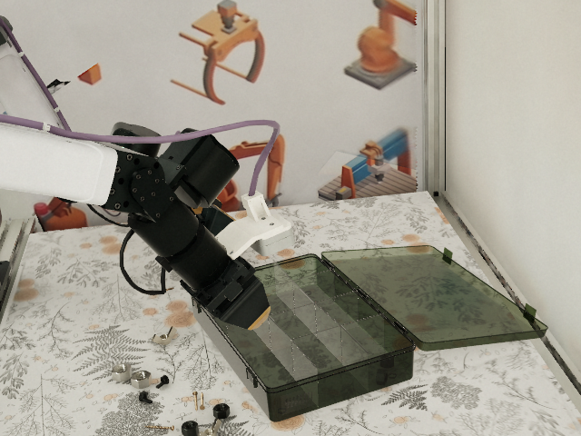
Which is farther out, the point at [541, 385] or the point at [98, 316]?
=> The point at [98, 316].
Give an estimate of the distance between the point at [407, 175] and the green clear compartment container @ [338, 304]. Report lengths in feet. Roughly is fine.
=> 2 ft.
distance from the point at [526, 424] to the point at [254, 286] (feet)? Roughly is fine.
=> 1 ft.
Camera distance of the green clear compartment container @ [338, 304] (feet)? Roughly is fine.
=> 4 ft.
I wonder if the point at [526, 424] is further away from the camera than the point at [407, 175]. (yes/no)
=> No.
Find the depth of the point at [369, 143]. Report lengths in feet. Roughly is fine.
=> 6 ft.
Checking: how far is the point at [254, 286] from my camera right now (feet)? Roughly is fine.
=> 3 ft.
